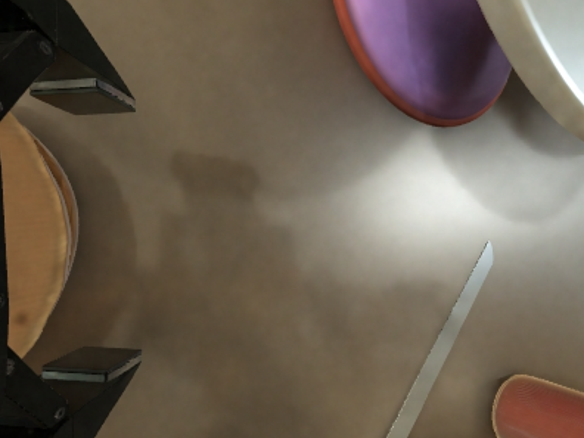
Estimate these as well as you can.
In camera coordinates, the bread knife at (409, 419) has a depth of 27.3 cm.
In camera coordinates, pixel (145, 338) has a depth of 19.2 cm.
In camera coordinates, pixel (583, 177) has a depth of 41.0 cm.
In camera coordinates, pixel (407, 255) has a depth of 28.1 cm.
